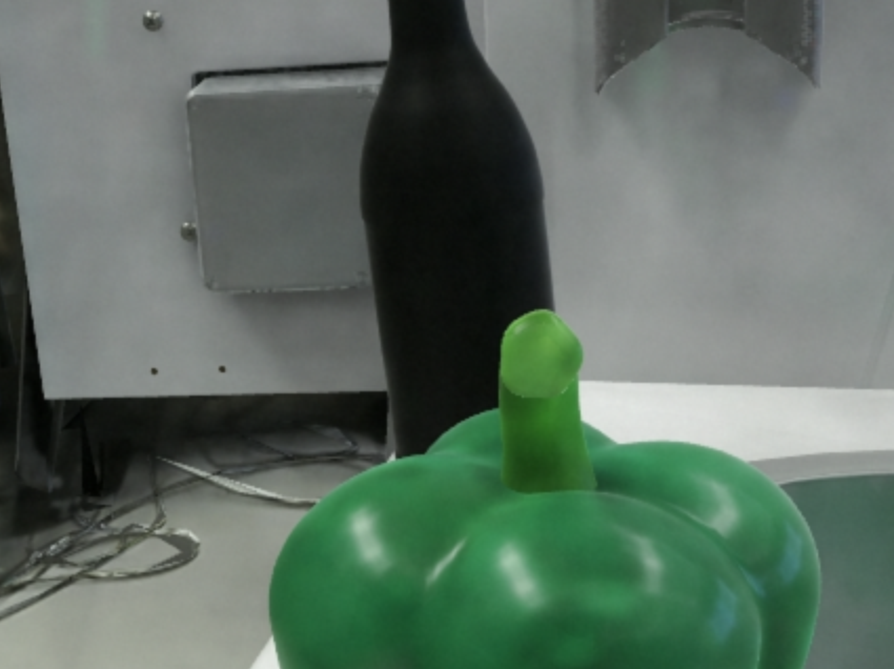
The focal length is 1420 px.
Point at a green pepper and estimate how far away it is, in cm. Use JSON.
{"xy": [575, 655], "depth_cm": 11.3}
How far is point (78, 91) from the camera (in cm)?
59.0
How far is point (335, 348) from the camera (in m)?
0.61
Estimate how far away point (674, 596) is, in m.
0.11
